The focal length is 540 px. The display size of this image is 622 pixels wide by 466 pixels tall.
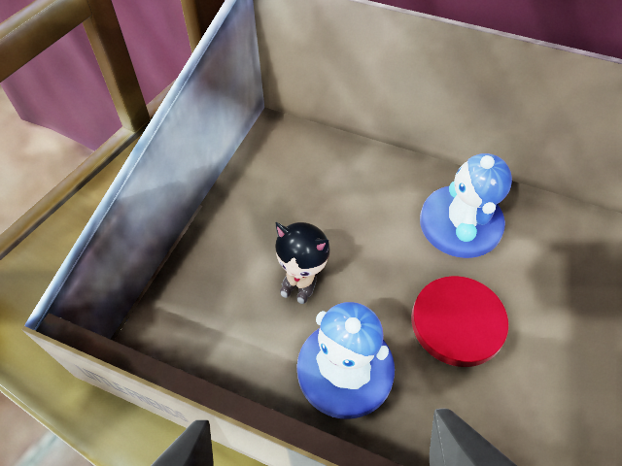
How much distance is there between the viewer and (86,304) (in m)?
0.235

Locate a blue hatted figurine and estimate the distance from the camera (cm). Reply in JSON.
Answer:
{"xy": [465, 220], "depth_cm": 27.7}

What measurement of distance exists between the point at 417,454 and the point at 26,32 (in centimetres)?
25.4

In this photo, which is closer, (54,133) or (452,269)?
(452,269)

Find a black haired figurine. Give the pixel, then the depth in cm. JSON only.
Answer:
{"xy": [305, 240], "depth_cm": 24.4}

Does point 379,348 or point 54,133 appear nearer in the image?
point 379,348

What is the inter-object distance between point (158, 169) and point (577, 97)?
201mm

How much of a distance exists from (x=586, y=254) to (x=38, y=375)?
11.14 inches

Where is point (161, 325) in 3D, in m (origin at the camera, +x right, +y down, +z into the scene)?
(-0.074, 0.046, 0.266)

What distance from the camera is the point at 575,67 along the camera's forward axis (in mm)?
244

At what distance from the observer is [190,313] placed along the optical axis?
0.270 meters

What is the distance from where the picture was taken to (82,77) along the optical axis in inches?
23.90

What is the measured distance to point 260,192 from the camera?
0.312 meters

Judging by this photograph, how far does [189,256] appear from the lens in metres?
0.288

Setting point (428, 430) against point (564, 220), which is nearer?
point (428, 430)

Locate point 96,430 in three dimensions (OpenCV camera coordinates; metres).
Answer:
(-0.096, 0.089, 0.241)

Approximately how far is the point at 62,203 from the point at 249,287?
12.5 cm

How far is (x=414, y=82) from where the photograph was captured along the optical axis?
0.287 m

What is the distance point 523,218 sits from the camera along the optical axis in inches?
11.78
